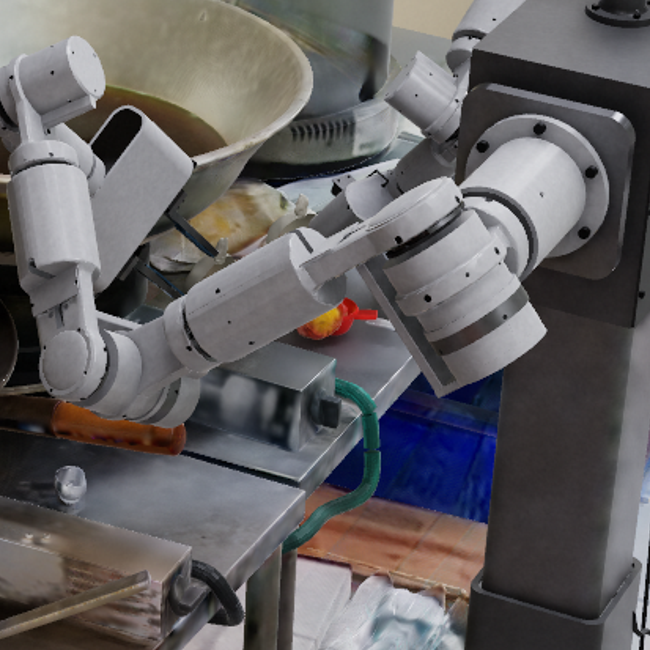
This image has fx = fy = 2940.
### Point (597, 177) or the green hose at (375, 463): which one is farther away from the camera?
The green hose at (375, 463).

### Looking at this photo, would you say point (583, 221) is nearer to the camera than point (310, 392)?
Yes.

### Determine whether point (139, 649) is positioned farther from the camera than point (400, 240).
Yes.

